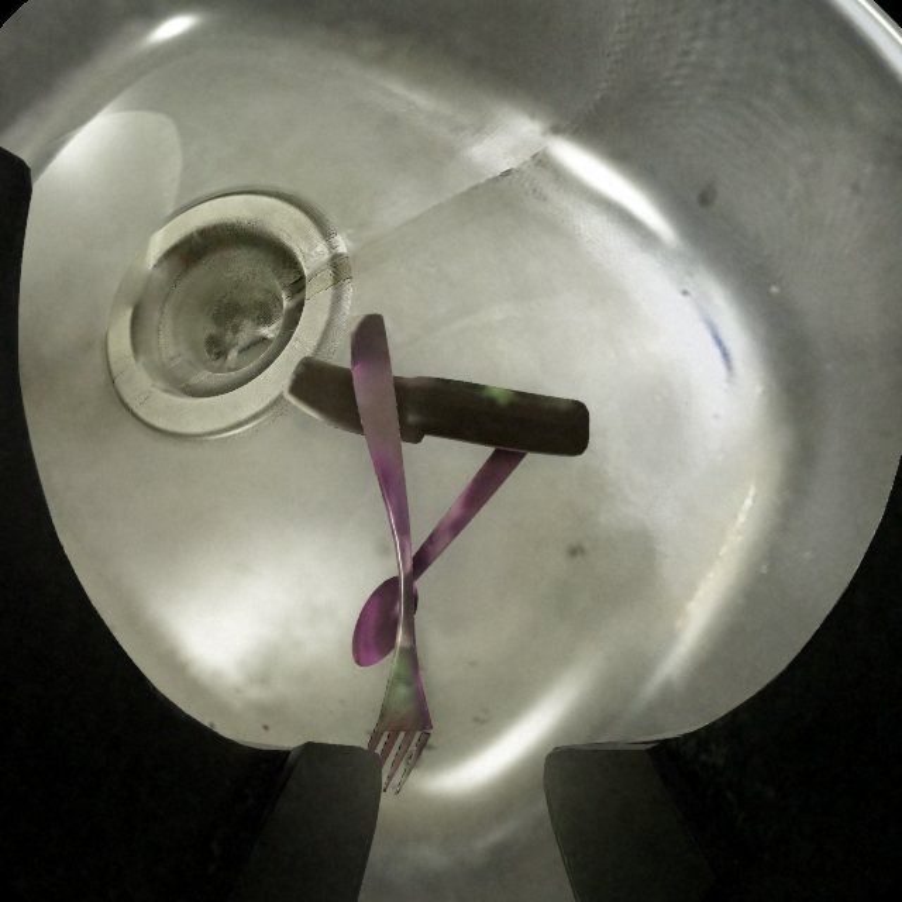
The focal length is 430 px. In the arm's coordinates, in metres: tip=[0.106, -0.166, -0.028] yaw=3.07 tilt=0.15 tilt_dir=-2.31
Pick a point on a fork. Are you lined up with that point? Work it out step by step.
Fork: at (408, 680)
Spot straight below the gripper: (438, 644)
Offset right in the image: about -0.012 m
Offset up in the image: about -0.010 m
Image right, in the arm's axes = (cos(yaw), sin(yaw)) = (cos(3.07), sin(3.07)) = (-0.997, 0.072)
Image up, in the arm's axes = (-sin(yaw), cos(yaw)) = (-0.072, -0.997)
Move = offset right * image right + offset up * image up = -0.012 * (-0.997, 0.072) + (-0.010) * (-0.072, -0.997) = (0.013, 0.009) m
New position = tip + move = (0.106, -0.166) + (0.013, 0.009) = (0.119, -0.157) m
Length of the move = sqrt(0.013^2 + 0.009^2) = 0.016 m
Lined up (within 0.02 m)? 0.016 < 0.02, so yes
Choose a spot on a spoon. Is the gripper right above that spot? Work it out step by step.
Spoon: at (450, 530)
Spot straight below the gripper: (438, 644)
Offset right in the image: about 0.004 m
Offset up in the image: about 0.045 m
Image right, in the arm's axes = (cos(yaw), sin(yaw)) = (cos(3.07), sin(3.07)) = (-0.997, 0.072)
Image up, in the arm's axes = (-sin(yaw), cos(yaw)) = (-0.072, -0.997)
Move = offset right * image right + offset up * image up = 0.004 * (-0.997, 0.072) + 0.045 * (-0.072, -0.997) = (-0.007, -0.045) m
New position = tip + move = (0.106, -0.166) + (-0.007, -0.045) = (0.099, -0.211) m
Length of the move = sqrt((-0.007)^2 + (-0.045)^2) = 0.046 m
Lined up (within 0.02 m)? 0.046 >= 0.02, so no
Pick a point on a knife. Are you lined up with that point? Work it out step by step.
Knife: at (464, 422)
Spot straight below the gripper: (438, 644)
Offset right in the image: about 0.008 m
Offset up in the image: about 0.084 m
Image right, in the arm's axes = (cos(yaw), sin(yaw)) = (cos(3.07), sin(3.07)) = (-0.997, 0.072)
Image up, in the arm's axes = (-sin(yaw), cos(yaw)) = (-0.072, -0.997)
Move = offset right * image right + offset up * image up = 0.008 * (-0.997, 0.072) + 0.084 * (-0.072, -0.997) = (-0.014, -0.083) m
New position = tip + move = (0.106, -0.166) + (-0.014, -0.083) = (0.092, -0.249) m
Length of the move = sqrt((-0.014)^2 + (-0.083)^2) = 0.084 m
Lined up (within 0.02 m)? 0.084 >= 0.02, so no
